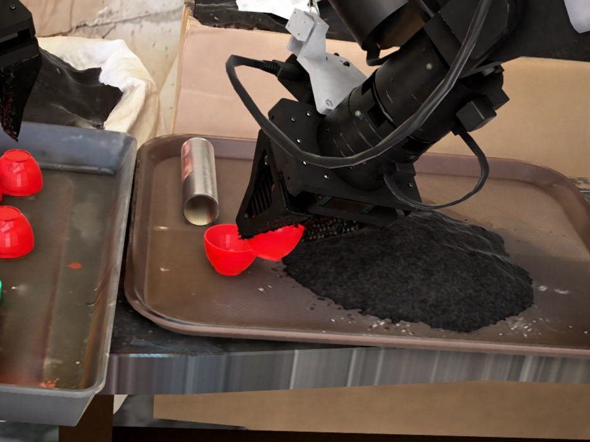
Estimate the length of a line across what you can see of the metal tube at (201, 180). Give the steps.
Physical span ≈ 2.8 cm
Opposite edges: (181, 182), (216, 180)
Span in pixels = √((216 − 181)² + (182 − 180)²) = 35 px
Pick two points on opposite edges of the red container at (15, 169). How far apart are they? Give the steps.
Physical span ≈ 4.0 cm
Opposite edges: (8, 150), (26, 195)
Span in pixels = √((26 − 8)² + (195 − 150)²) = 48 px
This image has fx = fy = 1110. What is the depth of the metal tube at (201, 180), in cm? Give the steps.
Distance = focal length × physical span / span in pixels = 1110 × 2.8 / 35 = 88.8 cm
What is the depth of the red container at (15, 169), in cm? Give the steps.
Distance = focal length × physical span / span in pixels = 1110 × 4.0 / 48 = 92.5 cm
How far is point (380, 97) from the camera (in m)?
0.643
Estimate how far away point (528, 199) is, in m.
0.987
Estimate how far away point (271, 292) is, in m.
0.802
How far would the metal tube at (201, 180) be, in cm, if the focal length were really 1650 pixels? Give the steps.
Distance = focal length × physical span / span in pixels = 1650 × 2.8 / 35 = 132.0 cm
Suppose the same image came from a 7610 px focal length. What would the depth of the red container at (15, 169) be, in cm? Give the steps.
Distance = focal length × physical span / span in pixels = 7610 × 4.0 / 48 = 634.2 cm
